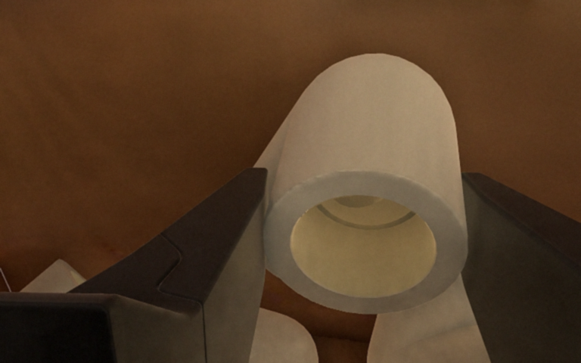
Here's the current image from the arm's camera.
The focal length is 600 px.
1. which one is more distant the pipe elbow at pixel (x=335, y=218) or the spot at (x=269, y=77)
the spot at (x=269, y=77)
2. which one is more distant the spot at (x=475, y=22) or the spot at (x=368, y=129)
the spot at (x=475, y=22)
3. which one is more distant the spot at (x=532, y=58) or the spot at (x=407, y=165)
the spot at (x=532, y=58)
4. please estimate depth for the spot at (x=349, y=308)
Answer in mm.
107mm
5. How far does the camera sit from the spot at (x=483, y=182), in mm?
102mm
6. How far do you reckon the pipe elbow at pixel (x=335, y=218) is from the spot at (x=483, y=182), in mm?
28mm
